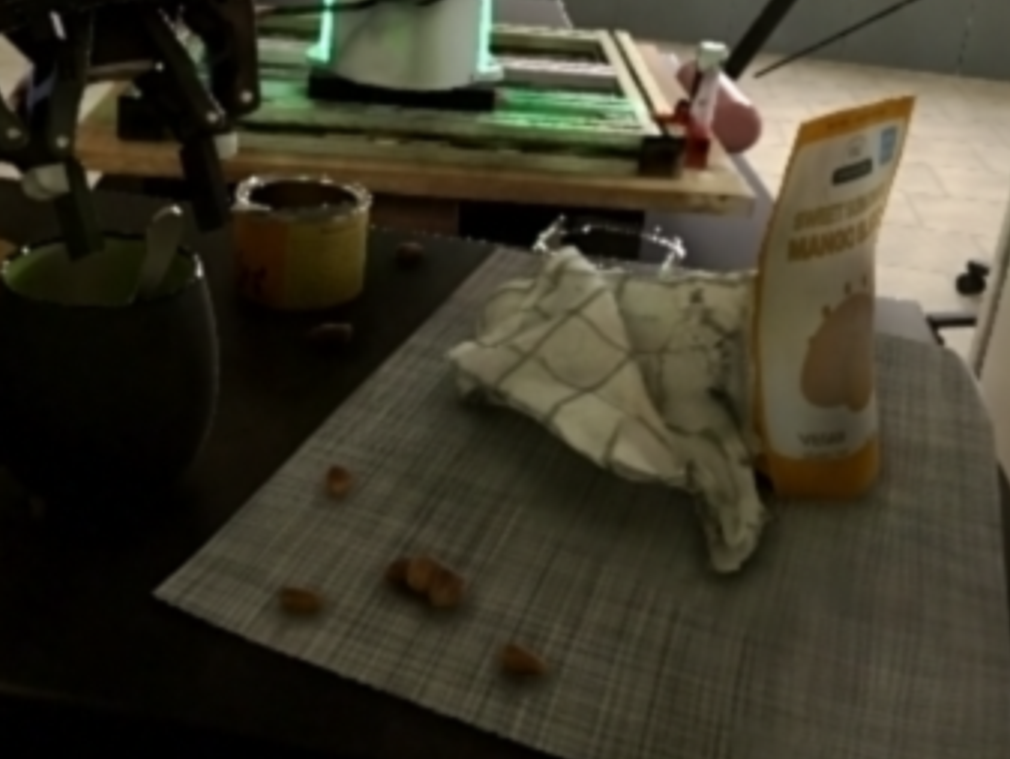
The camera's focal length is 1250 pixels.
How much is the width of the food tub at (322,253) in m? 0.082m
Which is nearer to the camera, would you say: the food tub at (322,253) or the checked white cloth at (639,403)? the checked white cloth
